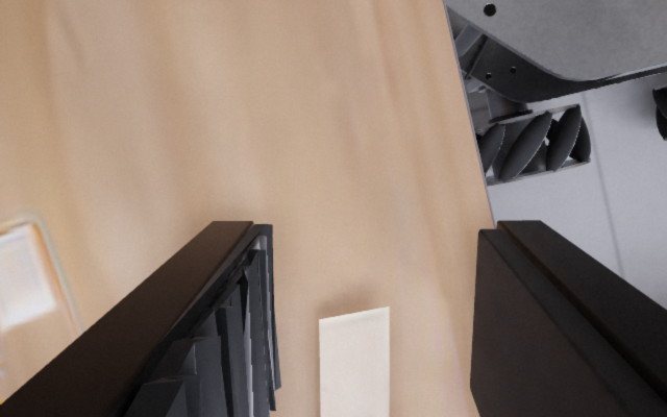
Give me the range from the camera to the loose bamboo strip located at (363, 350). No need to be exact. ~9 centimeters
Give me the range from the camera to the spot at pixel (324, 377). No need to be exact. ~10 centimeters
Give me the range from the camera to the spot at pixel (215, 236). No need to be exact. ~7 centimeters
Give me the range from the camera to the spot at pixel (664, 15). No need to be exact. ~50 centimeters
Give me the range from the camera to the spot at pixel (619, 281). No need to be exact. ~5 centimeters
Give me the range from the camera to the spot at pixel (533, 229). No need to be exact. ~7 centimeters
